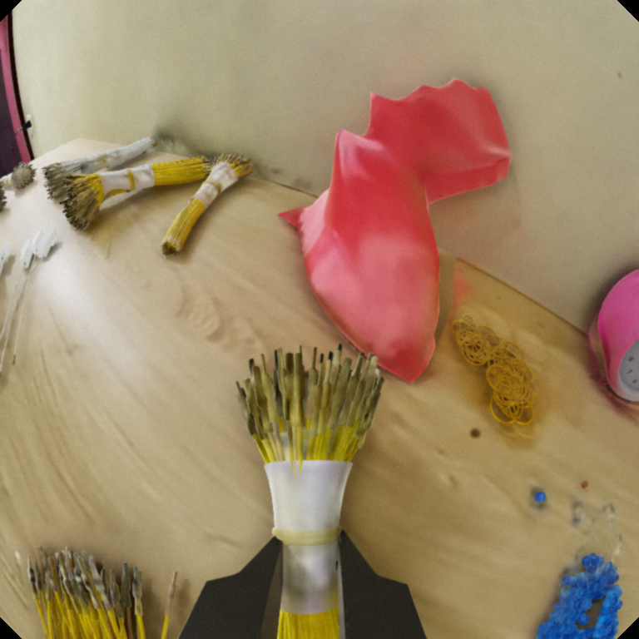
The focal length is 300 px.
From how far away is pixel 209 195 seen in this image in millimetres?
211

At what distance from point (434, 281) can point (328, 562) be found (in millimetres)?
127

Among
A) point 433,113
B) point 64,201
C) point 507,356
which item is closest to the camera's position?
point 433,113

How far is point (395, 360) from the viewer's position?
134 millimetres

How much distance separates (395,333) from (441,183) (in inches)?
3.45

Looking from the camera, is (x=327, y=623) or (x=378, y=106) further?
(x=378, y=106)

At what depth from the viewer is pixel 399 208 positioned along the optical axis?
13.0 cm

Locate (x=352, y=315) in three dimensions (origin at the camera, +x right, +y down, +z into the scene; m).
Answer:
(0.015, -0.002, 0.138)

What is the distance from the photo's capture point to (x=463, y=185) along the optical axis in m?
0.148

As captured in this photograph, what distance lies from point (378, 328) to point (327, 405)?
0.070 m

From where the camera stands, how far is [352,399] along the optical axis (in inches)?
2.94

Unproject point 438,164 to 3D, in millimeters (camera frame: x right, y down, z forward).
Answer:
(62, -80, 133)

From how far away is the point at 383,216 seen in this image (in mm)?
127

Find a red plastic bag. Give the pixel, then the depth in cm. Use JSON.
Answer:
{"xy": [388, 318], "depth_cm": 13.4}

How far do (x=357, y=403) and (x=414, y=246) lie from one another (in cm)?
8.9

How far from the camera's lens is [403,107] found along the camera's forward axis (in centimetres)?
11.8

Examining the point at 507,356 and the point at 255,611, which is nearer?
the point at 255,611

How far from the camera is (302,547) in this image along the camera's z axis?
6.1cm
